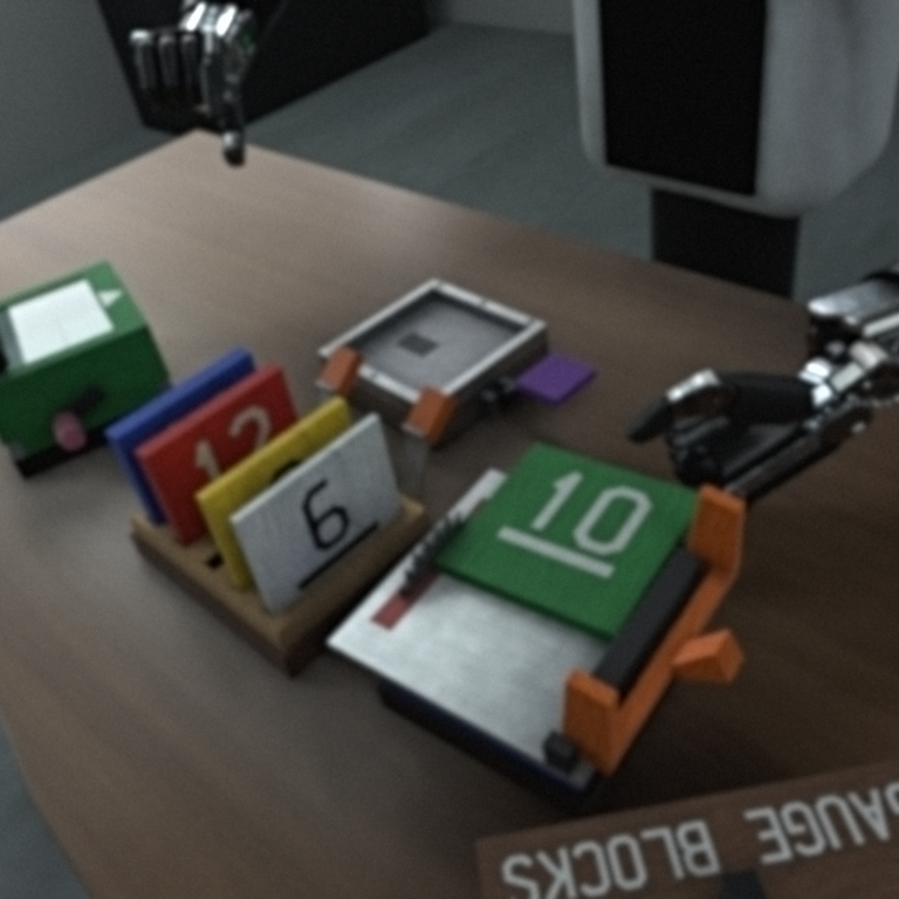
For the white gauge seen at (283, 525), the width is 0.113m.
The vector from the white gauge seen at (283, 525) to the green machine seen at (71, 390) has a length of 0.310m.
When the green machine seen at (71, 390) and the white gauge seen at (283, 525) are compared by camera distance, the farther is the green machine.
